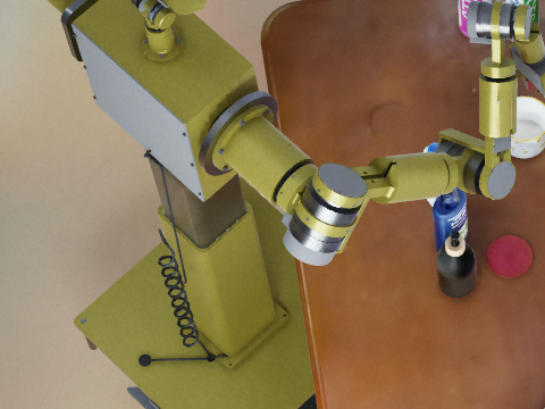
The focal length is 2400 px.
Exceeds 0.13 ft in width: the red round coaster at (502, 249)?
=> yes
